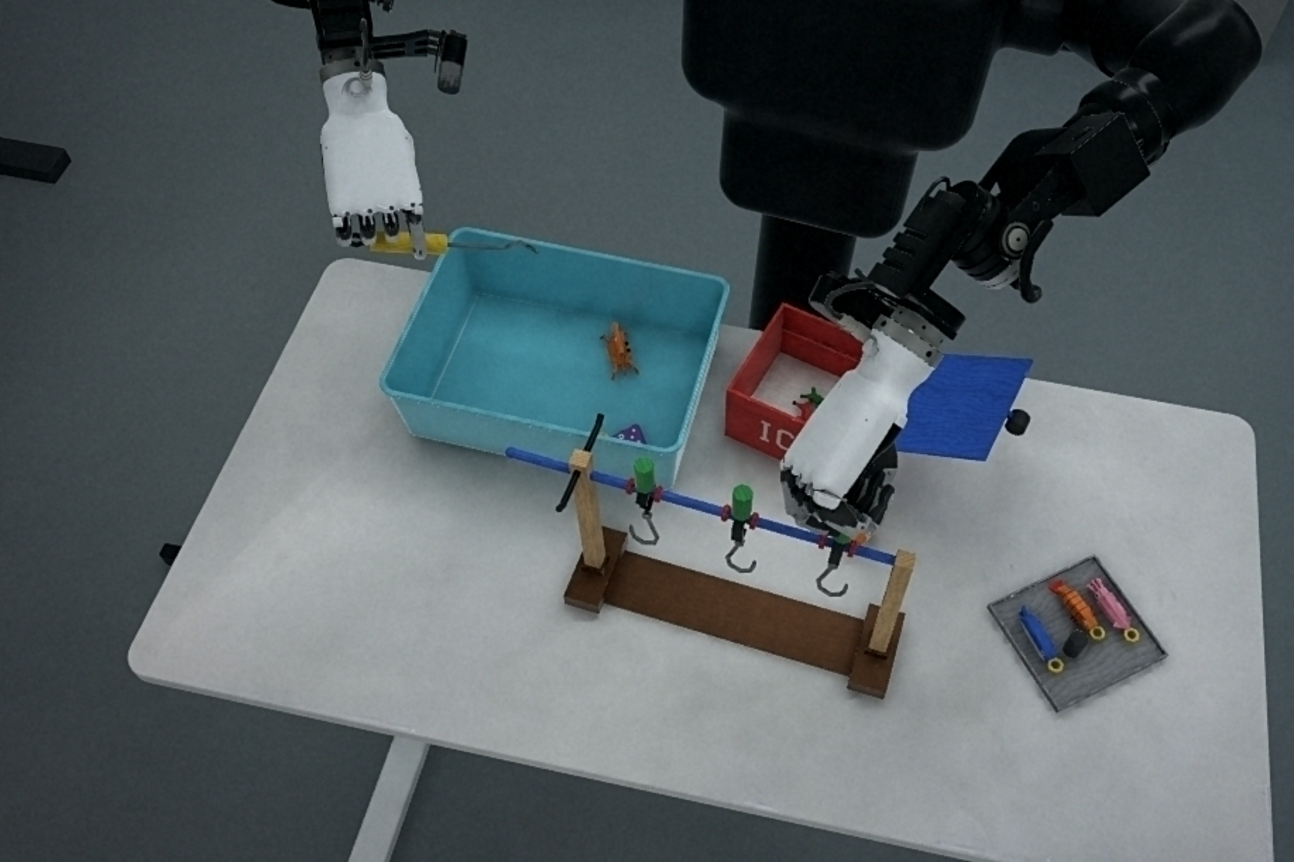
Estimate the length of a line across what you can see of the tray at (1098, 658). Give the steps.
Real span: about 12.2 cm
Edges: (1043, 578), (1113, 685)
Span in the image = sqrt((1113 - 1043)^2 + (685 - 578)^2) = 128 px
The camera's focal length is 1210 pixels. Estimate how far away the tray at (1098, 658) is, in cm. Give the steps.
Depth = focal length * real span / span in the image = 1210 * 12.2 / 128 = 115.3 cm
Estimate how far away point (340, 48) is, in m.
1.07
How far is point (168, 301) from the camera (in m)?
2.31
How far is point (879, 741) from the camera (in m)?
1.11
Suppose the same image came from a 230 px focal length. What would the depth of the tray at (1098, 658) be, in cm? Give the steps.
Depth = focal length * real span / span in the image = 230 * 12.2 / 128 = 21.9 cm
